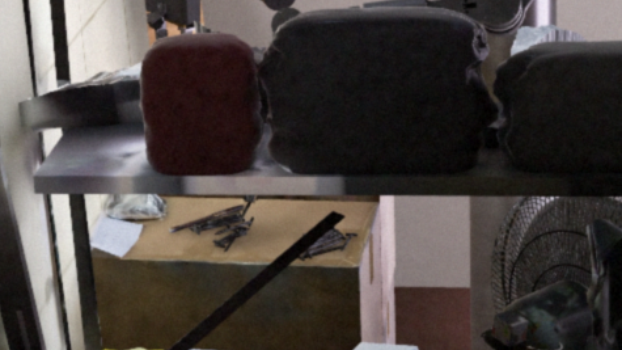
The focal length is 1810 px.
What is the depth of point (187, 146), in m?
2.303
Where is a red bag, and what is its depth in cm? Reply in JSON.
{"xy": [185, 84], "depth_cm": 228.1}
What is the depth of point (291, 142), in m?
2.300
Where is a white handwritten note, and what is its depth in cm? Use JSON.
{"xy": [114, 241], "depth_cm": 290.2}
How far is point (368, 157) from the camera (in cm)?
228.1
